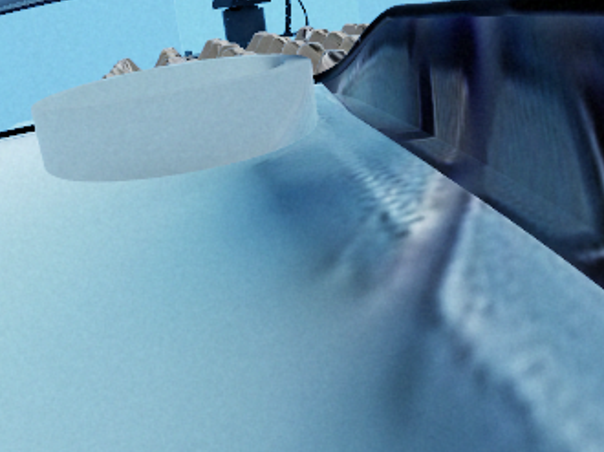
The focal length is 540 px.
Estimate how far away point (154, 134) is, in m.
0.12
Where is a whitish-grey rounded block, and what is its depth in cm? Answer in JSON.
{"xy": [207, 130], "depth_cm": 12.6}
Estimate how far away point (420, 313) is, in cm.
6.1
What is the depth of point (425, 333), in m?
0.06
